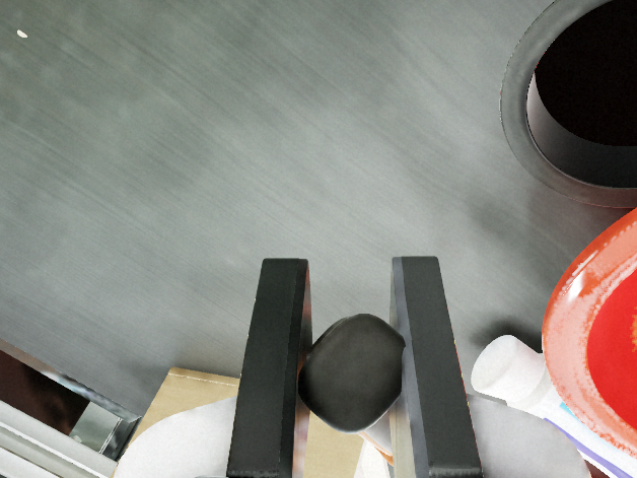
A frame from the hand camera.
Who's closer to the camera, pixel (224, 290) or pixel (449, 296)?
pixel (449, 296)
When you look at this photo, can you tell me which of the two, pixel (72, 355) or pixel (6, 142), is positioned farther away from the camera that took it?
pixel (72, 355)
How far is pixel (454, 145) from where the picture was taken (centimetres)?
22.3 centimeters
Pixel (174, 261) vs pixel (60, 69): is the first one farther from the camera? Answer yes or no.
yes
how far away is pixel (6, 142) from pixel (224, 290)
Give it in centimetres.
12.8 centimeters
